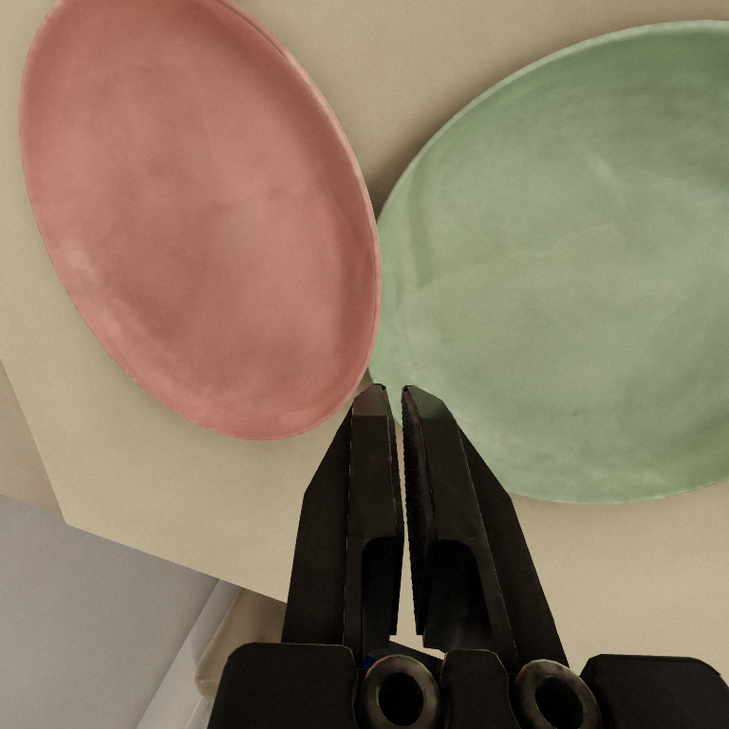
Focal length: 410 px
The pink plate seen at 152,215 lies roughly 17.4 cm from the fingertips.
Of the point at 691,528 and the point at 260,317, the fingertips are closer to the point at 260,317.
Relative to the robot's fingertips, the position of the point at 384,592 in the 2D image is lower.
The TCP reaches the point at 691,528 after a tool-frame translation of 17.4 cm to the right, 13.8 cm down and 7.2 cm forward.
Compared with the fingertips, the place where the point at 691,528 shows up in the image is lower.
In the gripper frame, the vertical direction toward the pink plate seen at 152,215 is up.
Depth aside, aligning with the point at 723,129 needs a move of 11.0 cm to the right and 5.8 cm up.
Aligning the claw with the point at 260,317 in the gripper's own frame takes 6.3 cm to the left and 2.4 cm down.
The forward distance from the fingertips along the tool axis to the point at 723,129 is 7.3 cm.
